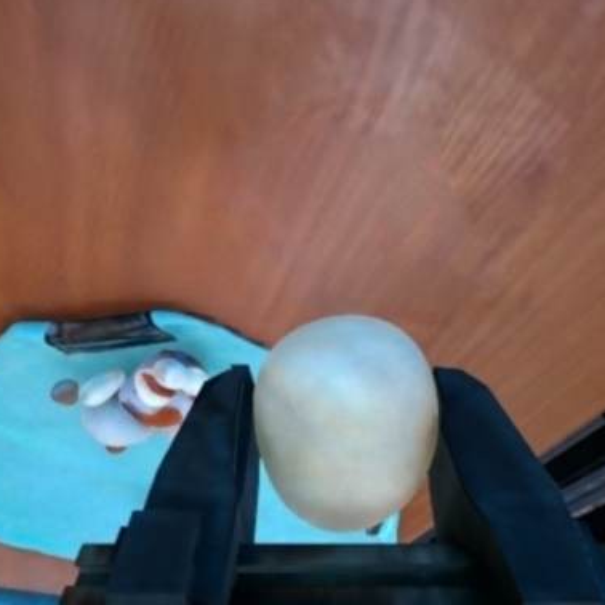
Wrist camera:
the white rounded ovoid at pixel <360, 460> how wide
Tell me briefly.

Close to 1.5 in.

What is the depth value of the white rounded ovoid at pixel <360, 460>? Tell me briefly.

Roughly 3.3 in from the viewpoint.

